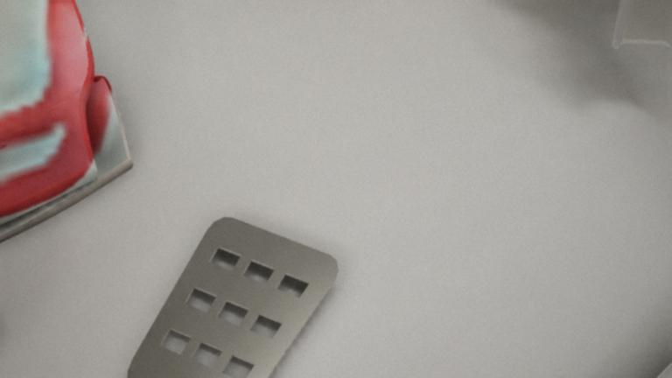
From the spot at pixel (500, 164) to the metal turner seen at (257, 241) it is 7.0 cm.
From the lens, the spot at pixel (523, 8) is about 23.9 cm away.
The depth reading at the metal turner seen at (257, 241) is 17.1 cm.
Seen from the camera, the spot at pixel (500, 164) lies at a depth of 19.8 cm.
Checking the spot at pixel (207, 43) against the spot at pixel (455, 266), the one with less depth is the spot at pixel (455, 266).
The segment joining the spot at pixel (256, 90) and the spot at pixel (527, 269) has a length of 8.9 cm.
